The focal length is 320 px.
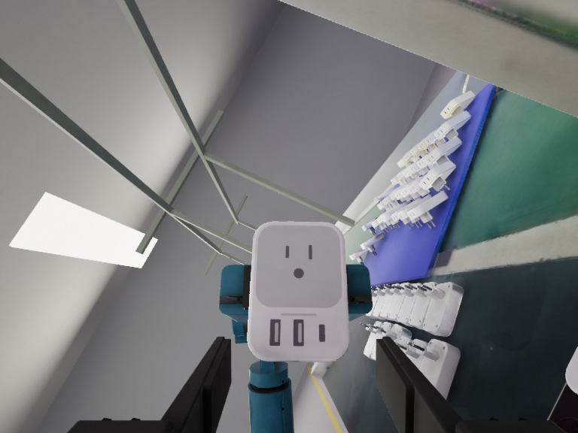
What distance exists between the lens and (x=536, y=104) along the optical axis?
0.577m

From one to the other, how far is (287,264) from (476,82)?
3.450 ft

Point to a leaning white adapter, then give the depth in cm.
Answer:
[447, 127], 81.0 cm

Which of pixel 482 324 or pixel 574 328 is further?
pixel 482 324

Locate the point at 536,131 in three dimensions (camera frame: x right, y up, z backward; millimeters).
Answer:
(411, 142, -535)

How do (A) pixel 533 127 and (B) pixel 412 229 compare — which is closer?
(A) pixel 533 127

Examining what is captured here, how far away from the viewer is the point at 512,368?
35.4cm

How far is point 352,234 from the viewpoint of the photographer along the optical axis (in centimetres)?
208.6

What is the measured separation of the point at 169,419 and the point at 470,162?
2.577ft

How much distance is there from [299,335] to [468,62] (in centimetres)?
20.2

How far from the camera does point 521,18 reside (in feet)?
0.541

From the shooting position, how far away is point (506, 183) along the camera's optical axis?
1.816 feet

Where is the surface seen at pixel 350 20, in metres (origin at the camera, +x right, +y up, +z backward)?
(0.042, 0.133, -0.219)

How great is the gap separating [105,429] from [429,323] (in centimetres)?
54.3

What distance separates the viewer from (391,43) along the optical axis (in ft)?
0.730

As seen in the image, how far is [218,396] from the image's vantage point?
0.129 meters

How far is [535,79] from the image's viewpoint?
7.77 inches

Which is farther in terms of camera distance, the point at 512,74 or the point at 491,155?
the point at 491,155
